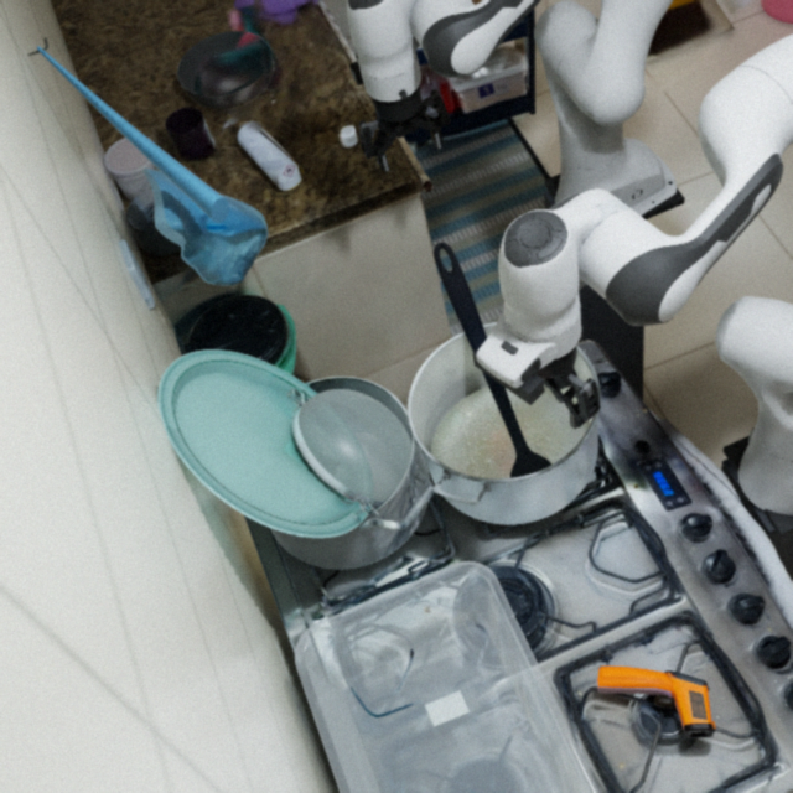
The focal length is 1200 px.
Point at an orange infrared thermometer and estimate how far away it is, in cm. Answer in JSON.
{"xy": [688, 706], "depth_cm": 156.9}
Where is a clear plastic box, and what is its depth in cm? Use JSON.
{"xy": [462, 739], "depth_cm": 163.3}
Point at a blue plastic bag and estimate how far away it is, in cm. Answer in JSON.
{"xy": [201, 223], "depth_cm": 192.0}
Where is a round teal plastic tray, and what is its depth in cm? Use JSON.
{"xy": [207, 428], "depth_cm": 163.1}
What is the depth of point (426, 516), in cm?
187.4
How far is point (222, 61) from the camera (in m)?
2.625
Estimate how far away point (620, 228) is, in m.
1.305
